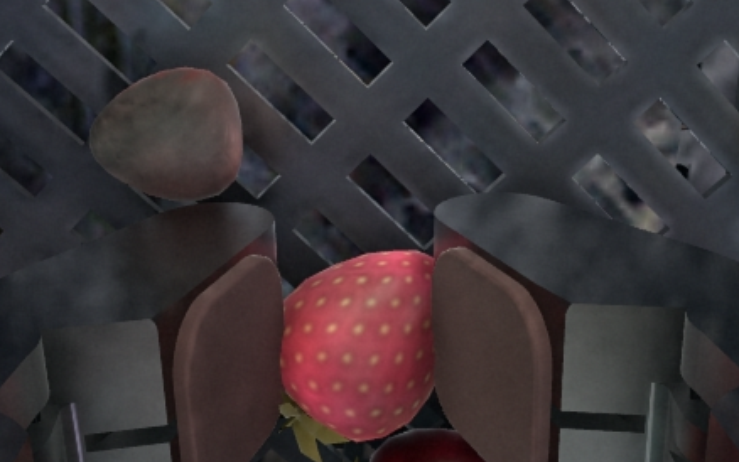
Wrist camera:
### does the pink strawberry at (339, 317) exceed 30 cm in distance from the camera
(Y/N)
N

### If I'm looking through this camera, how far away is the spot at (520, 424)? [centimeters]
13.2

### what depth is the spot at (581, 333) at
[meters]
0.123

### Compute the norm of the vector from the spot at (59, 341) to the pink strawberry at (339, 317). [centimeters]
4.6

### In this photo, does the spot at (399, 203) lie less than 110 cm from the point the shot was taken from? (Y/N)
Y

